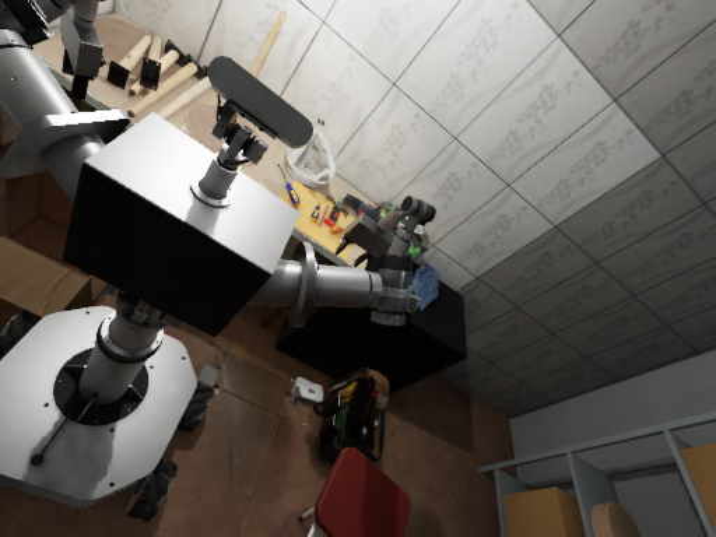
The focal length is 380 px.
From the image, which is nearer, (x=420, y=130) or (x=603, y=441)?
(x=420, y=130)

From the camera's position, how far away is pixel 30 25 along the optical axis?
1.869 feet

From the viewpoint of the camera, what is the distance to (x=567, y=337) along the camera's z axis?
2.200 m

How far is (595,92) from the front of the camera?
4.360ft

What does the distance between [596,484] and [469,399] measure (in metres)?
0.889

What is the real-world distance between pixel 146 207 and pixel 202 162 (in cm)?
13.3

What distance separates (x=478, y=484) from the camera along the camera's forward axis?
236.8 centimetres

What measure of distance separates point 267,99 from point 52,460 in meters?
1.156

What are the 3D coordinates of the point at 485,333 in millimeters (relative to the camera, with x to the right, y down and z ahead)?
(771, 392, 2277)

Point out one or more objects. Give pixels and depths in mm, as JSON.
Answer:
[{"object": "black tool bag", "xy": [364, 417], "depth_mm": 1760}, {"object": "wooden leg", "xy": [172, 58], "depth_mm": 1339}, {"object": "white plastic bag", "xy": [311, 178], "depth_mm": 1460}]

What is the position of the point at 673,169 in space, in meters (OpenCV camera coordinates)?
(1.226, -0.383, 1.469)

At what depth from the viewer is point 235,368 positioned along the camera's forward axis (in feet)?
5.929

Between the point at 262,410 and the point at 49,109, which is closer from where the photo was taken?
the point at 49,109

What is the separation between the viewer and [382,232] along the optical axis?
1129mm

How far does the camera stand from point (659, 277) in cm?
182.1

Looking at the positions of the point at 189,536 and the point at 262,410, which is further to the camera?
the point at 262,410

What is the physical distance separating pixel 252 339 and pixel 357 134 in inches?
44.48

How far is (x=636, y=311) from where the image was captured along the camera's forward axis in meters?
1.985
